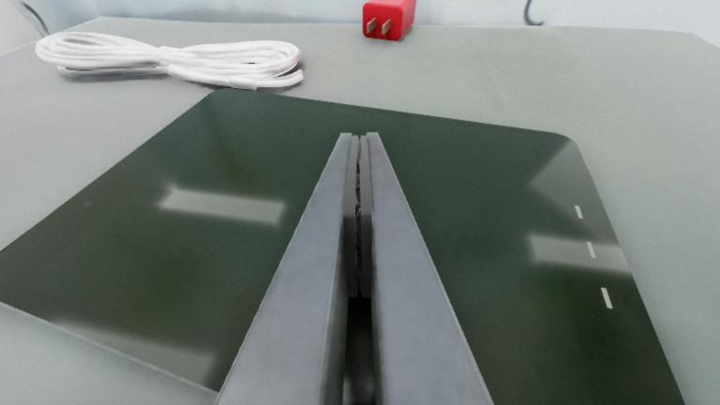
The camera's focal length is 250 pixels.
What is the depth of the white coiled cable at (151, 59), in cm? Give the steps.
Actual span ≈ 17.5 cm
Endpoints: (37, 54), (294, 66)
Span in the image = √((294 - 37)² + (66 - 54)²) = 257 px
Depth = focal length × actual span / span in the image = 250 × 17.5 / 257 = 17.0 cm
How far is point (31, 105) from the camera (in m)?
0.160
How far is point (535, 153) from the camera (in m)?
0.111
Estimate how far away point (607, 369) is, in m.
0.060
